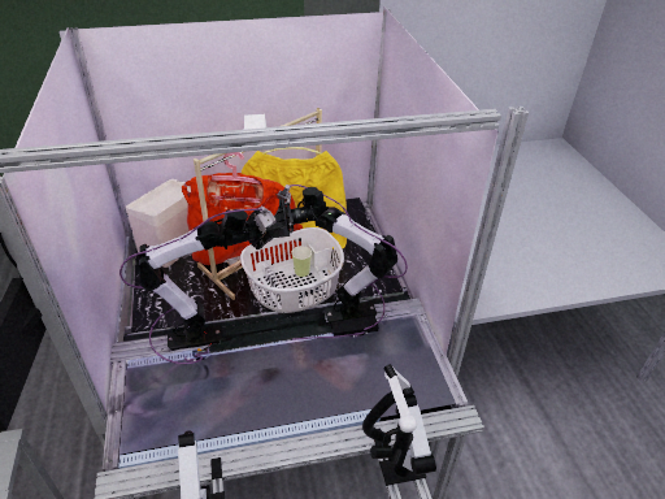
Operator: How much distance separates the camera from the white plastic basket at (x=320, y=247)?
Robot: 2.42 m.
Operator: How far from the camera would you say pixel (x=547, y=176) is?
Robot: 3.06 m.
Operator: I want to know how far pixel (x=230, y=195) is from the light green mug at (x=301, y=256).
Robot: 0.42 m.
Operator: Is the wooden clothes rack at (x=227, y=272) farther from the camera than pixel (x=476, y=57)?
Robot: No.
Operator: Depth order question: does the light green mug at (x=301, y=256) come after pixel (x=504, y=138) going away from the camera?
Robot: Yes.
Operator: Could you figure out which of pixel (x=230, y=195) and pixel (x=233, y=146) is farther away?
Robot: Pixel (x=230, y=195).
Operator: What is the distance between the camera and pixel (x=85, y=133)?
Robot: 2.08 m.
